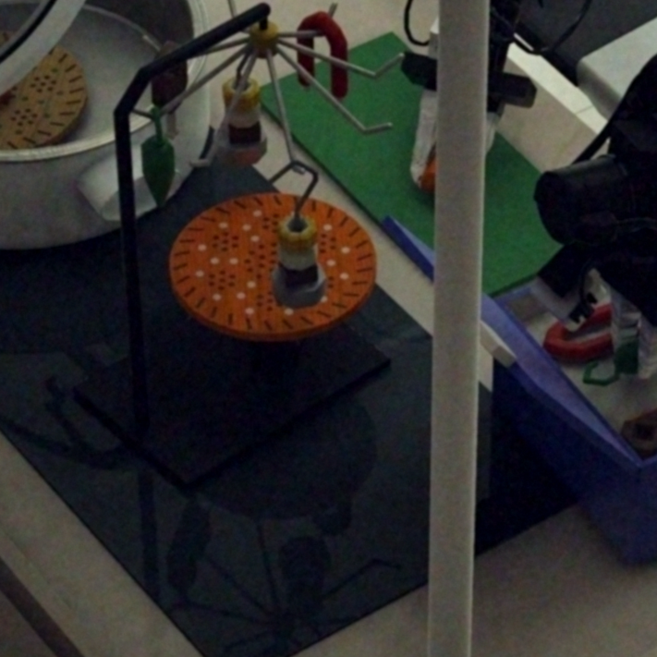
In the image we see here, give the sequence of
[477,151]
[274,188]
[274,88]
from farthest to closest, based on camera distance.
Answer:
[274,188], [274,88], [477,151]

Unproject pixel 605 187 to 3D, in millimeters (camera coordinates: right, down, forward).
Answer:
(200, -102, 2597)

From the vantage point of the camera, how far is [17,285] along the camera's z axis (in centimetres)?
297.9

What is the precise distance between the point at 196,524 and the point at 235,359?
176mm

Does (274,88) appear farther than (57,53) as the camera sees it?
No

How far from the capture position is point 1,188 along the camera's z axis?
2.948 metres

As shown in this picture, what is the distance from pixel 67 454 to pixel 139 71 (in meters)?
0.370

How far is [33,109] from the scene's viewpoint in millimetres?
3065

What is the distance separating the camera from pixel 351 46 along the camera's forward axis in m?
3.205

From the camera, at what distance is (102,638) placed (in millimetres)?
2702

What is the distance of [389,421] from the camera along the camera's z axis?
9.381 ft

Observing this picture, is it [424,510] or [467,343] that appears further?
[424,510]

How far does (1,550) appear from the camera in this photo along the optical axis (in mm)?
2731

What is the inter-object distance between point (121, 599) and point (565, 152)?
2.056 feet

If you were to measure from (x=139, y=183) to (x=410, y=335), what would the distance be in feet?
0.856

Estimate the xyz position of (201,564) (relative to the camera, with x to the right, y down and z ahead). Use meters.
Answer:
(-0.097, 0.180, 2.751)

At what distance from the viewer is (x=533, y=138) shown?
122.53 inches
